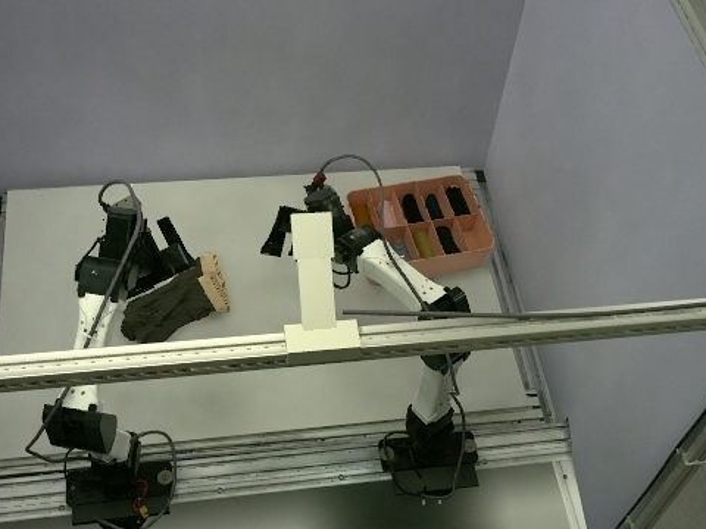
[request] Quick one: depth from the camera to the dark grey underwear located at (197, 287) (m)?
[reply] 2.26 m.
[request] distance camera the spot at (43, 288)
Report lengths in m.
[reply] 2.26 m.
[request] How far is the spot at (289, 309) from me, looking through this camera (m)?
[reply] 2.28 m.
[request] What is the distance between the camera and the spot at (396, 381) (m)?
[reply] 2.19 m.
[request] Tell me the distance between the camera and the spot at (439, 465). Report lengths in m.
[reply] 2.05 m.
